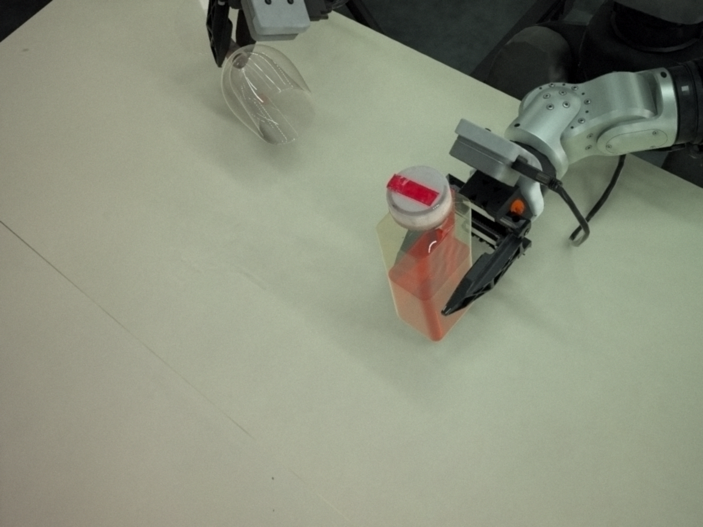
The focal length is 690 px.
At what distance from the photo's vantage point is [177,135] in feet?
2.301

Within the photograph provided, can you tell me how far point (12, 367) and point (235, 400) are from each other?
0.666 ft

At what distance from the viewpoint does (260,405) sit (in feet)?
1.796

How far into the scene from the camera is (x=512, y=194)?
502mm

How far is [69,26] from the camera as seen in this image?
80.9cm

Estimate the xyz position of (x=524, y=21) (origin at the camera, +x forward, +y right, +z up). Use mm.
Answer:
(1597, 398, 556)

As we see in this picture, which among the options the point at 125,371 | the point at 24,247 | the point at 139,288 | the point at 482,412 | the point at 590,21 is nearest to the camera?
the point at 482,412

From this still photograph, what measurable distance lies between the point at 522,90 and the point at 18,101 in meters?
0.569

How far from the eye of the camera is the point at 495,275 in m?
0.501

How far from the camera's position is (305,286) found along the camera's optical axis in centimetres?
59.5

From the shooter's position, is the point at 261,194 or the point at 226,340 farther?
the point at 261,194

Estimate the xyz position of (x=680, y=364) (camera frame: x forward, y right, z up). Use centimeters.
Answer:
(52.0, 24.6, -7.5)

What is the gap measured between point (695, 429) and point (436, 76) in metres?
0.399

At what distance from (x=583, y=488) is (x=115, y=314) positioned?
1.326 ft

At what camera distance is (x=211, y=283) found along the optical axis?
609 millimetres

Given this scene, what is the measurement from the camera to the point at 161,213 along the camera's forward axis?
2.150ft

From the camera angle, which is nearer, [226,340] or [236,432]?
[236,432]
